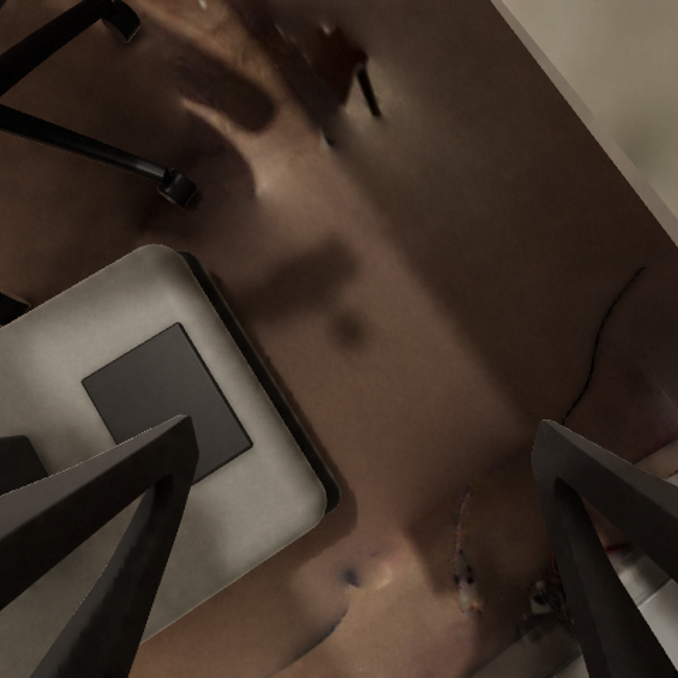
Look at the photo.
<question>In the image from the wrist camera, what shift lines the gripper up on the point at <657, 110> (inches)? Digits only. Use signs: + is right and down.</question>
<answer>[+2.4, -3.0]</answer>
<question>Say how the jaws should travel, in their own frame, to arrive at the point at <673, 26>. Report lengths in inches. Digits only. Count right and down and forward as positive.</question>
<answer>[+2.2, -3.5, +0.3]</answer>
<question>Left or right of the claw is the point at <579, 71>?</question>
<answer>right</answer>
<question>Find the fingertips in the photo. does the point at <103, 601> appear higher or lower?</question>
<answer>lower</answer>
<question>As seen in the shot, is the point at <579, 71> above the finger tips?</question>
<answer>yes</answer>
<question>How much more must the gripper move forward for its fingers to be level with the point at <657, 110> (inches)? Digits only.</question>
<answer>0.5</answer>
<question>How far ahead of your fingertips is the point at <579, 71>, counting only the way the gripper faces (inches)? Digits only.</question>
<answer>1.1</answer>
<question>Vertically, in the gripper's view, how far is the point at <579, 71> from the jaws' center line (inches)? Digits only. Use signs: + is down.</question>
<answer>-3.3</answer>
